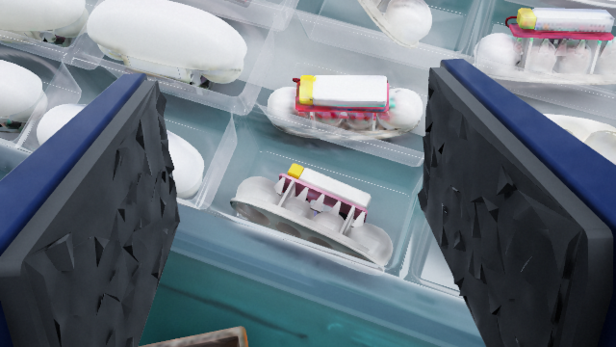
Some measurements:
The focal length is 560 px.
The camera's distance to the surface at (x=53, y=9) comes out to 0.212 m.
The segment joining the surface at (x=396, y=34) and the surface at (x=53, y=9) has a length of 0.130 m.
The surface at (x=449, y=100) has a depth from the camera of 0.075 m.
